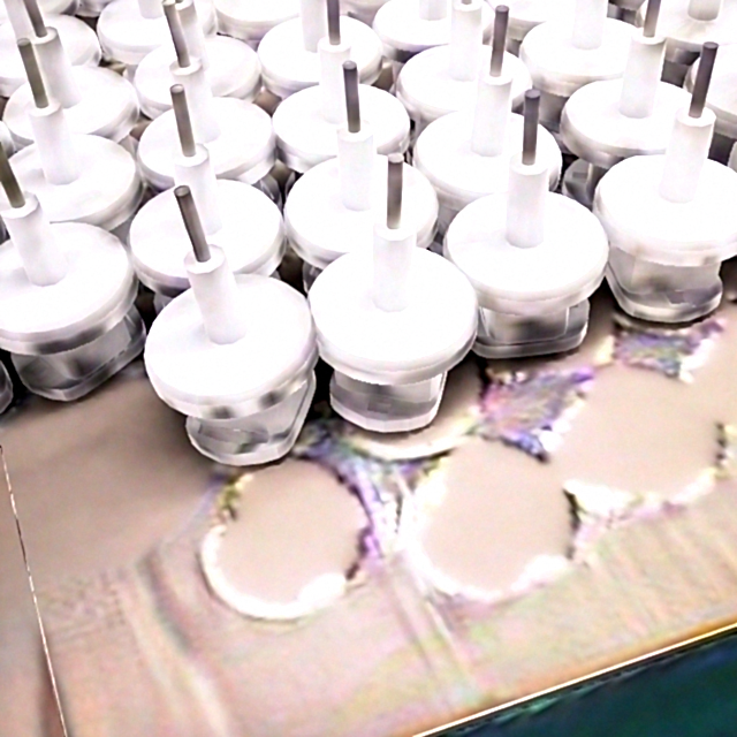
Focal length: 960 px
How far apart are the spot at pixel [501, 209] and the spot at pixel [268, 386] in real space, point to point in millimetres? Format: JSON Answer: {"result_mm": 71}
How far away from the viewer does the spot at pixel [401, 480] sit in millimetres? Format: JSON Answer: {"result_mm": 201}
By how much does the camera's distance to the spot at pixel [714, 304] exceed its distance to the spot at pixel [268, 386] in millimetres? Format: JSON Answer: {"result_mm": 40}
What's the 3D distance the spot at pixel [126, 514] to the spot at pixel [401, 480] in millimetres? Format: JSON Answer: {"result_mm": 58}
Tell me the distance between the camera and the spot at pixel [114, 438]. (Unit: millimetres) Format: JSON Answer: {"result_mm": 213}
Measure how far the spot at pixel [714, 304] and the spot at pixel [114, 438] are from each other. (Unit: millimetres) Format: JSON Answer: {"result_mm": 141}
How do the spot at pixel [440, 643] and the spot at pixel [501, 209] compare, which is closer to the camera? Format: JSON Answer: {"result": "spot at pixel [440, 643]"}
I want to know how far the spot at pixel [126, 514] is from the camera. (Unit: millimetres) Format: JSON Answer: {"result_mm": 199}
